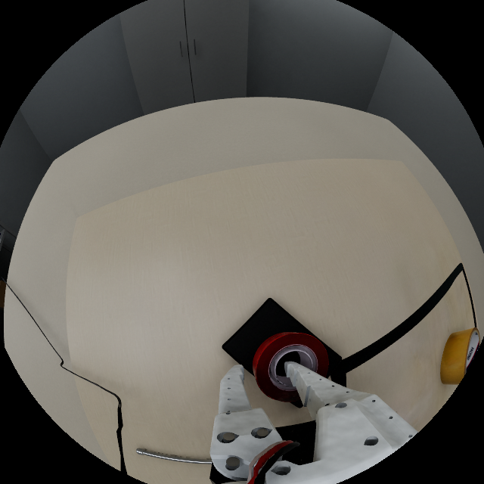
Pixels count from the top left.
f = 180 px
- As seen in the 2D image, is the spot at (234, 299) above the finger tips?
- yes
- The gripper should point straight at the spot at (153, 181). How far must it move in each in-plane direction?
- left by 15.2 cm; up by 19.5 cm
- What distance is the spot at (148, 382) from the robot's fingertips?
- 11.4 cm
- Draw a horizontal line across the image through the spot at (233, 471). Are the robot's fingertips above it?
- yes
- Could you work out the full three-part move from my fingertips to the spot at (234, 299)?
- left by 2.4 cm; up by 4.0 cm; forward by 4.9 cm
